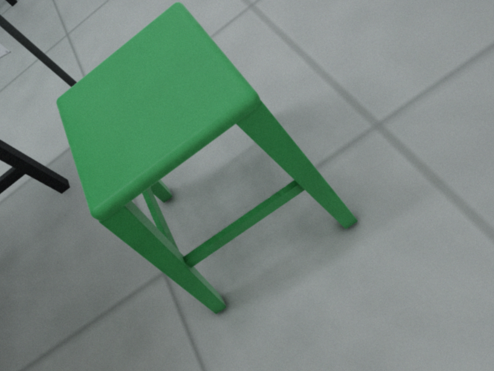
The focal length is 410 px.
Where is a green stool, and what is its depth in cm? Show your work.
Pixel: (181, 77)
Endpoints: (115, 234), (268, 110)
Span in pixels = sqrt((268 - 115)**2 + (234 - 110)**2) = 197 px
Physical span ~ 28.1 cm
Distance = focal length * physical span / span in pixels = 410 * 28.1 / 197 = 58.5 cm
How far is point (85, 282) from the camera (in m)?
1.094
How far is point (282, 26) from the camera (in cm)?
116.1
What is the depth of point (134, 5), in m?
1.566
